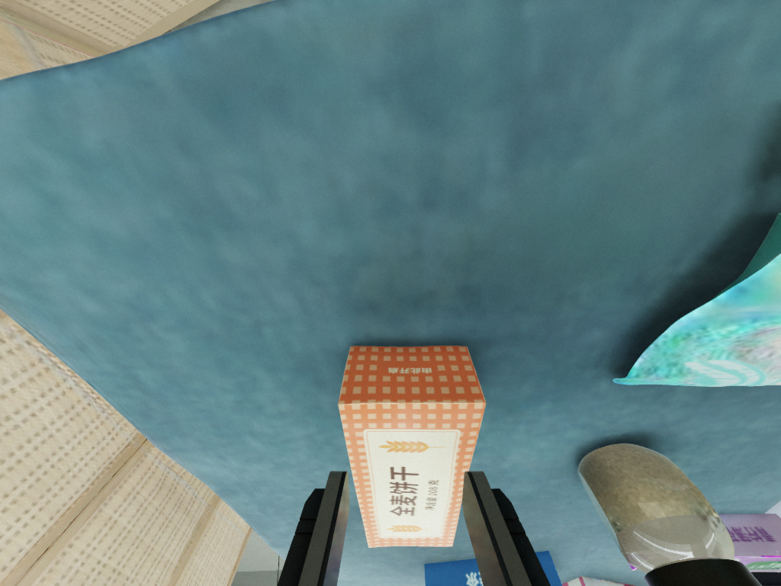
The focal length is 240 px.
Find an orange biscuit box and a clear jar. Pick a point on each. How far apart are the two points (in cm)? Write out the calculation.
Orange biscuit box: pixel (412, 465), depth: about 17.4 cm
Clear jar: pixel (642, 516), depth: about 19.4 cm
Difference in the image plane: about 19.3 cm
Depth difference = 19.4 - 17.4 = 2.0 cm
Total distance = sqrt(difference in the image plane^2 + depth difference^2) = sqrt(19.3^2 + 2.0^2) = 19.4 cm
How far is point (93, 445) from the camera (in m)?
0.53
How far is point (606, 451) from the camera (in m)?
0.24
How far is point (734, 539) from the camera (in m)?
0.29
